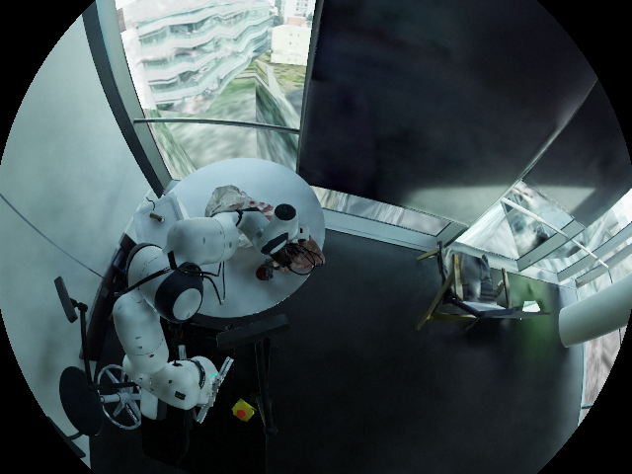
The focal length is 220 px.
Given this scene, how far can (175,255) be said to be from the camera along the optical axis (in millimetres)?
377

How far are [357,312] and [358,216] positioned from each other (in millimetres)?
922

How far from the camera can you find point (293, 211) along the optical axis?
702 mm

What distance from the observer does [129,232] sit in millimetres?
1518

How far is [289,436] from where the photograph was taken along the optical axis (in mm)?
1149

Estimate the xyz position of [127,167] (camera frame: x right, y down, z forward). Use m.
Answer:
(-1.592, -0.589, 1.351)

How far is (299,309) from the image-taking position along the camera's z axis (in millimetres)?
1658

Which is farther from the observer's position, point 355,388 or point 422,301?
point 422,301

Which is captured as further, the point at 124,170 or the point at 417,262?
the point at 417,262

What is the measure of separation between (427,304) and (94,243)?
2.877 m

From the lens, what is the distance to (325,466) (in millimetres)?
1034

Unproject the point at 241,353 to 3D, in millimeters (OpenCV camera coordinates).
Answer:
(-313, 488, 816)

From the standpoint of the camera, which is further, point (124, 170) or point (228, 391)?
point (124, 170)

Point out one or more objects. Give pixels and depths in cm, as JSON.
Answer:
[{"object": "stop button", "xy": [242, 407], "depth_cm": 65.2}, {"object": "red green artificial plant", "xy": [266, 272], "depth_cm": 94.0}]

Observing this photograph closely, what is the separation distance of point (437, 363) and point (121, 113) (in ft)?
11.010

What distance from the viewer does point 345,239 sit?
2.021 metres

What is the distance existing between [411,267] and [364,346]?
2.841 ft

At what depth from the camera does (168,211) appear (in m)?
0.918
